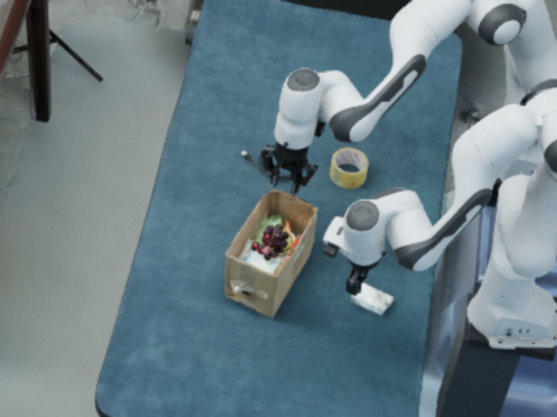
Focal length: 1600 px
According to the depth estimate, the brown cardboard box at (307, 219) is 12.4 feet from the camera.
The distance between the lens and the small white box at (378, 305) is 12.3 feet.
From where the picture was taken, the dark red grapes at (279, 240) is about 12.2 feet away.
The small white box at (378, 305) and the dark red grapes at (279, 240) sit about 0.9 feet from each other.
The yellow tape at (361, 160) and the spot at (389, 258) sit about 1.0 feet from each other.
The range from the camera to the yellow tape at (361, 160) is 13.2 feet.
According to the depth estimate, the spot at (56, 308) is 15.1 feet from the camera.
